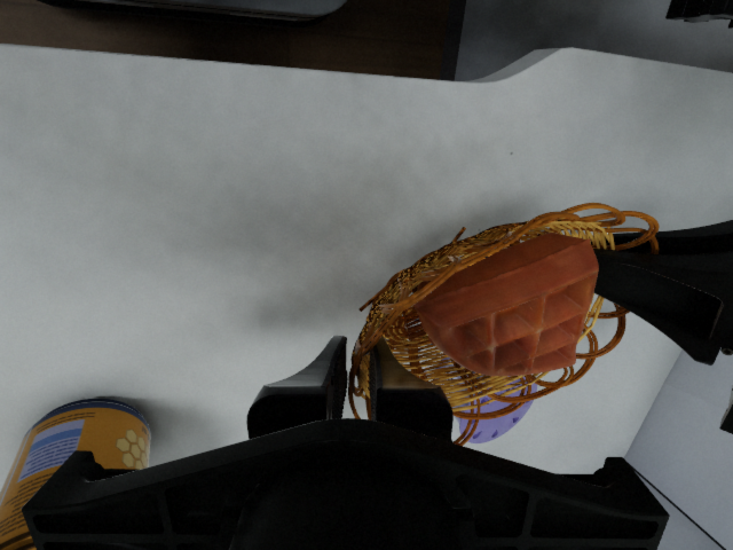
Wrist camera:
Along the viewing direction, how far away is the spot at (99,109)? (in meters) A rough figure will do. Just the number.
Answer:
0.17
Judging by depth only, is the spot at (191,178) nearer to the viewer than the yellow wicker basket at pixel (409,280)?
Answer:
No
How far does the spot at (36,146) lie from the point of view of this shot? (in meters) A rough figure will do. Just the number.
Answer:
0.16
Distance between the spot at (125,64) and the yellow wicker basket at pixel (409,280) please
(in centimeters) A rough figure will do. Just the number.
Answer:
15
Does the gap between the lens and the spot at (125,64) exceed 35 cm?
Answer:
No
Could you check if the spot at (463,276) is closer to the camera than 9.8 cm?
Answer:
No
